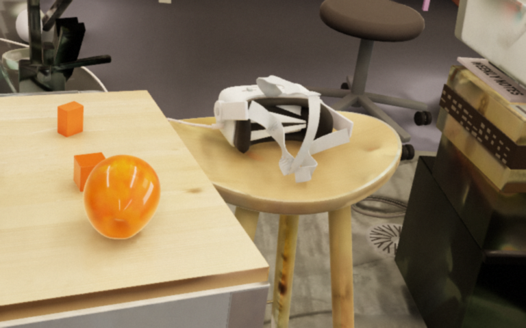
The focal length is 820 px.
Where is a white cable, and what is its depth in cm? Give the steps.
Pixel: (214, 126)
Opposite edges: (173, 122), (223, 127)
Span in the image = sqrt((223 - 173)^2 + (127 - 122)^2) = 50 px
Actual span: about 8.4 cm
Depth = focal length * actual span / span in the image = 820 * 8.4 / 50 = 137.8 cm
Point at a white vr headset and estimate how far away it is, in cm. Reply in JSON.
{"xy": [310, 122], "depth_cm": 115.6}
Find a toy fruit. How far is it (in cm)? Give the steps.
Pixel: (106, 197)
Opposite edges: (91, 224), (150, 165)
Span in the image = sqrt((150 - 91)^2 + (224 - 165)^2) = 83 px
Actual span: about 8.4 cm
Depth = focal length * actual span / span in the image = 820 * 8.4 / 83 = 83.0 cm
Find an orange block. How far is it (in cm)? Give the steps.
Pixel: (68, 119)
Opposite edges: (70, 102), (70, 135)
Span in the image = 135 - 102 = 33 px
Actual span: about 4.2 cm
Depth = focal length * actual span / span in the image = 820 * 4.2 / 33 = 104.4 cm
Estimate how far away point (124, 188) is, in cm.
79.7
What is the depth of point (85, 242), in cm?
82.0
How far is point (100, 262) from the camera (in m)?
0.794
